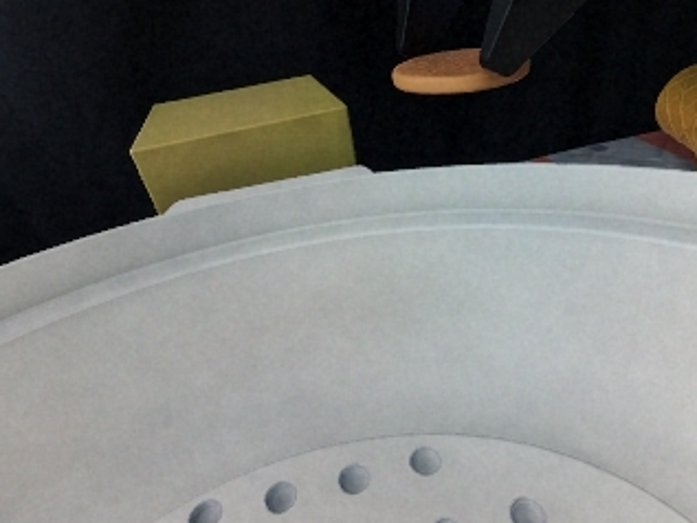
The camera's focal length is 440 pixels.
Which one's further back, the spot at x=509, y=354 or the flat round brown cookie located at x=447, y=67?
flat round brown cookie located at x=447, y=67

Which one's further back, the spot at x=425, y=262 or the spot at x=517, y=515?
spot at x=425, y=262

Which one's further back, the spot at x=689, y=495 or the spot at x=209, y=97?
spot at x=209, y=97

Which one's further back, the spot at x=172, y=359 or the spot at x=572, y=475?
spot at x=172, y=359

The flat round brown cookie located at x=447, y=67 from the spot at x=509, y=354, distance? (Unit: centimetres) A rough figure will do. Leave out the unit.
9

